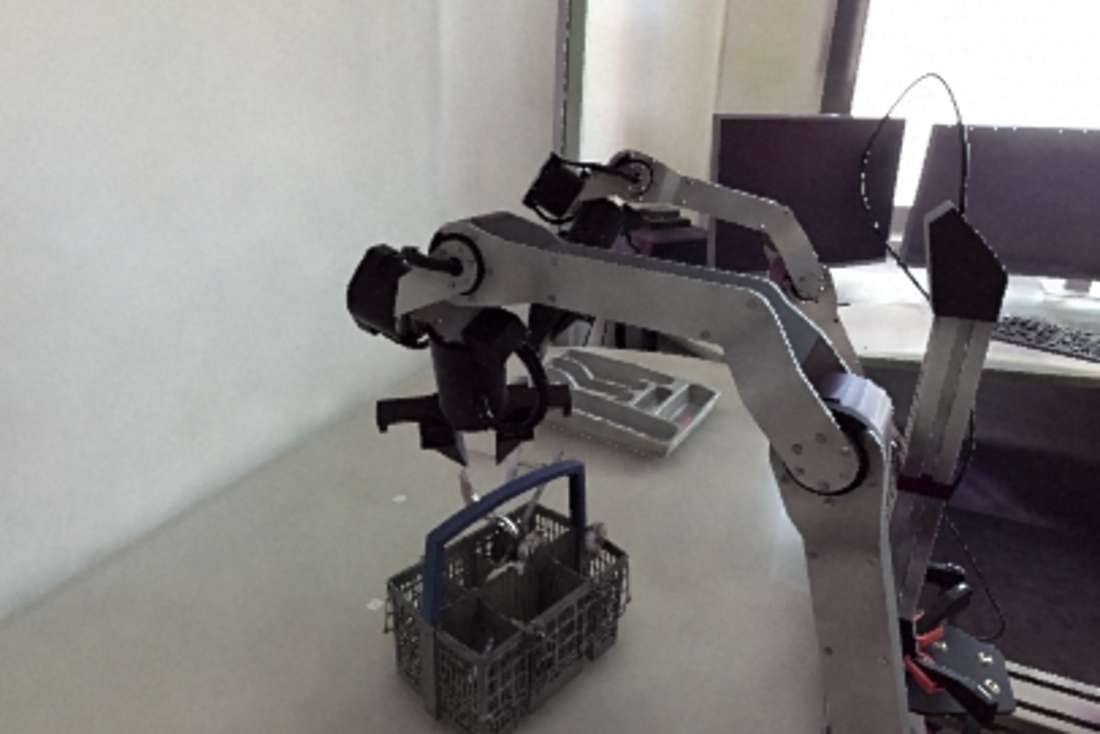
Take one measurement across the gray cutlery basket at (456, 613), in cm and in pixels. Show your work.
True size: about 23.6 cm
Opposite edges: (404, 682), (579, 551)
Size in pixels = sqrt((579 - 404)^2 + (682 - 551)^2) = 219 px
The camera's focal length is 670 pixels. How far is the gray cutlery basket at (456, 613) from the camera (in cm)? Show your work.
Distance from the camera = focal length * true size / size in pixels = 670 * 23.6 / 219 = 72.2 cm
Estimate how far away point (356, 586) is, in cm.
85.3
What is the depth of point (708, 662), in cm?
74.5
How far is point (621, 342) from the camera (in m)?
2.27
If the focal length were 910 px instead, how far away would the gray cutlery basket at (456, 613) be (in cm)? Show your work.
Distance from the camera = focal length * true size / size in pixels = 910 * 23.6 / 219 = 98.1 cm
